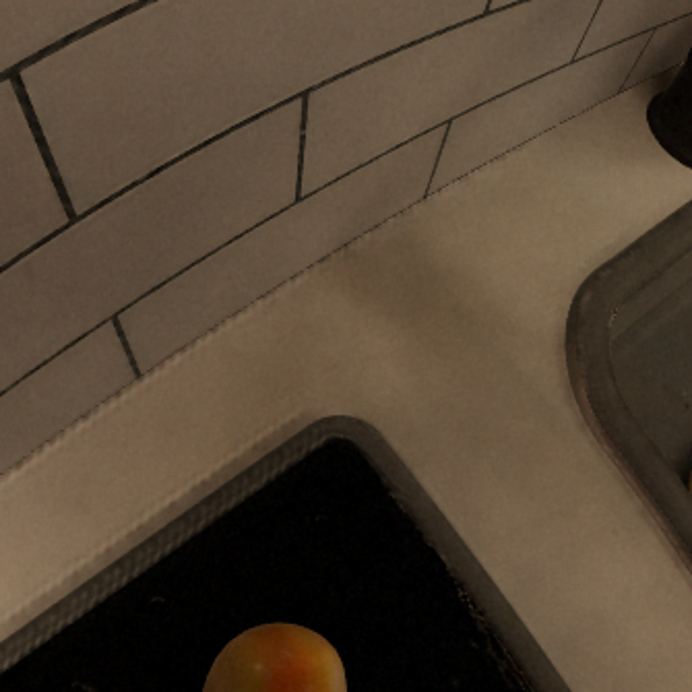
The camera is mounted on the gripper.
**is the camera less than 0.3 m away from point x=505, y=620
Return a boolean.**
True

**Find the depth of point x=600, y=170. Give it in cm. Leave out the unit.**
23.2

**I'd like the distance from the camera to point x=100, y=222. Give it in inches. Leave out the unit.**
4.8

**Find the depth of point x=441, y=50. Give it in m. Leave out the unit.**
0.152

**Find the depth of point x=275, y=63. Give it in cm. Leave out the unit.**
12.0

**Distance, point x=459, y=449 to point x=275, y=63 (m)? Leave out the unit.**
0.108

